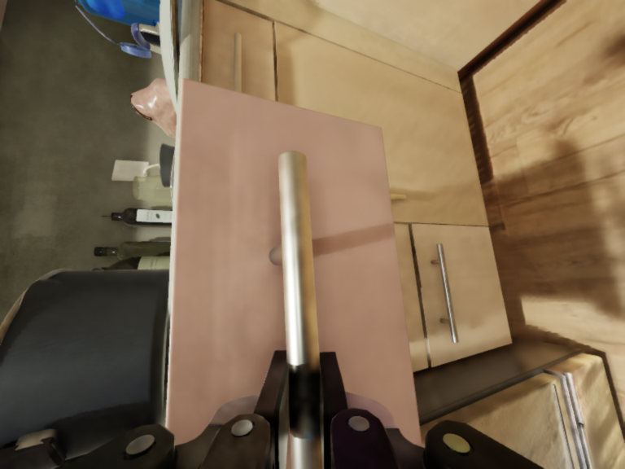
how far past the drawer at 465,264 is pixel 32,75, depth-wise
Reply in plain English.
Answer:
Close to 19.9 centimetres.
Which sits closer to the camera, the dark bottle at 138,220 or pixel 401,376, in this frame? Reply in plain English.
Answer:
Pixel 401,376.
How far does the drawer at 465,264 sit from the dark bottle at 138,220? Reply in plain English.
Answer:
Around 96.1 centimetres.
